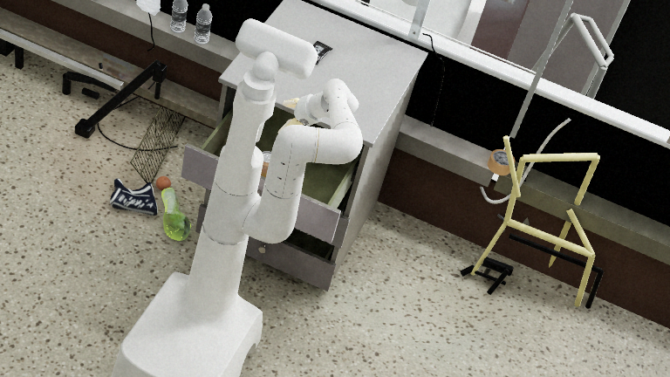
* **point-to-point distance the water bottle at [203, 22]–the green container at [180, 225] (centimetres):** 83
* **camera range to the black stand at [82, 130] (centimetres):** 467
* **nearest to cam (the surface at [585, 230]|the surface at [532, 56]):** surface at [585, 230]
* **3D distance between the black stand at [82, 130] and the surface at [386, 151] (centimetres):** 133
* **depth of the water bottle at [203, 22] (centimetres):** 447
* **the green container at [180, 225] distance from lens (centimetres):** 438
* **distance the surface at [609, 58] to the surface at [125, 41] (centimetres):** 203
